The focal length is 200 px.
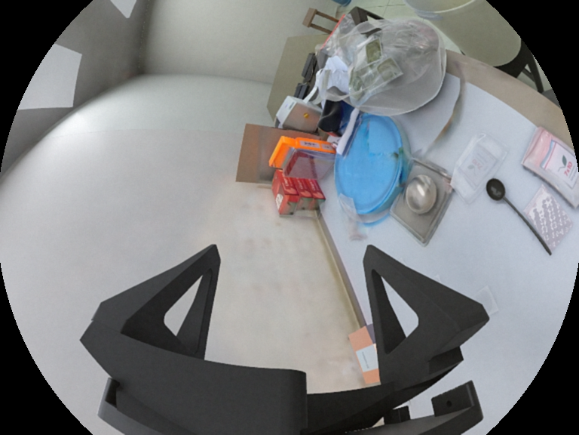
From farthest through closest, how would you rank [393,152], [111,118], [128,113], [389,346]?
[128,113]
[111,118]
[393,152]
[389,346]

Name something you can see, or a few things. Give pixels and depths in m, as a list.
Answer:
- red carton (302, 189): 0.835 m
- large clear bag (398, 78): 0.271 m
- orange clear plastic case (292, 152): 0.718 m
- translucent plastic pouch (470, 164): 0.283 m
- small steel bowl (418, 197): 0.419 m

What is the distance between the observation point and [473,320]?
3.7 centimetres

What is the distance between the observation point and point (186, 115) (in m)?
1.322

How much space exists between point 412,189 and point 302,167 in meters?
0.437

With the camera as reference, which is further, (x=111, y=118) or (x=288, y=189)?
(x=111, y=118)

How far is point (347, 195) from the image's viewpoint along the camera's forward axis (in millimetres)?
661

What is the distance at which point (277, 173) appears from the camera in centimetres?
87.2

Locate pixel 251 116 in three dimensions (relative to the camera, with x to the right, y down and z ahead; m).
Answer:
(-0.335, -0.885, 1.604)

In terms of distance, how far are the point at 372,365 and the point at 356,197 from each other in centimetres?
51.3

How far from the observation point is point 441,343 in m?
0.042

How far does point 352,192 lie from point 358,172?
0.224ft

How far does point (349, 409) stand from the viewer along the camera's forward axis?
0.175ft

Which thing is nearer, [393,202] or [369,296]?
[369,296]

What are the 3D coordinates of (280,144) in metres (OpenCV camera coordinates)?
(-0.031, -0.259, 0.688)

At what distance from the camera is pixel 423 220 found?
1.334 ft

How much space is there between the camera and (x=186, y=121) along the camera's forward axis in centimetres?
125.5

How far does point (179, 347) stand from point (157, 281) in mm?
30
